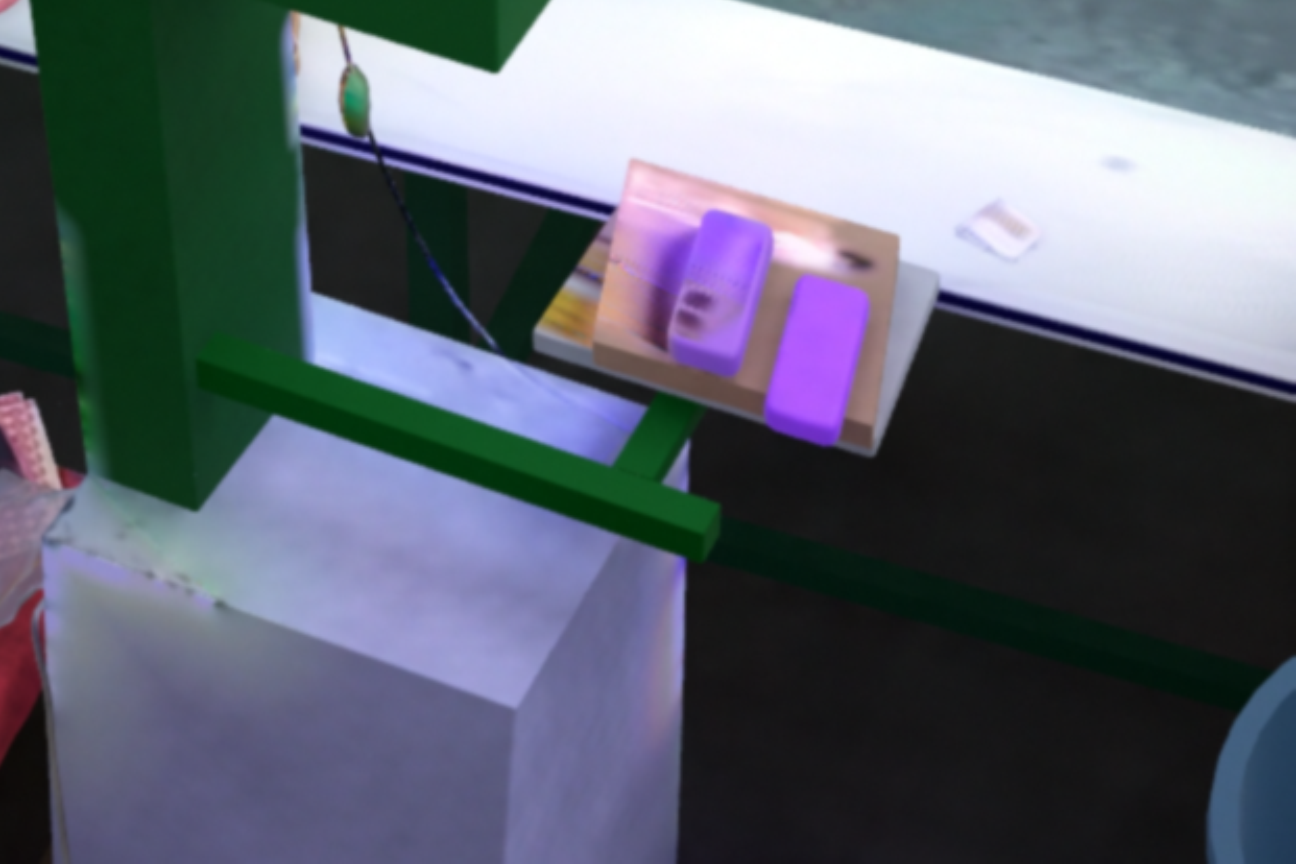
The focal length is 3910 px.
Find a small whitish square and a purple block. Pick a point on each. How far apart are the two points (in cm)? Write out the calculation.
Small whitish square: pixel (1004, 220), depth: about 282.2 cm
Purple block: pixel (819, 326), depth: about 259.8 cm
Offset in the image plane: about 17.3 cm
Depth offset = 282.2 - 259.8 = 22.4 cm
Total distance = sqrt(offset in the image plane^2 + depth offset^2) = sqrt(17.3^2 + 22.4^2) = 28.3 cm
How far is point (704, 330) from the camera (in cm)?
259.7
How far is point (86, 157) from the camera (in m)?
2.560
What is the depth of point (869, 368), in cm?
260.2
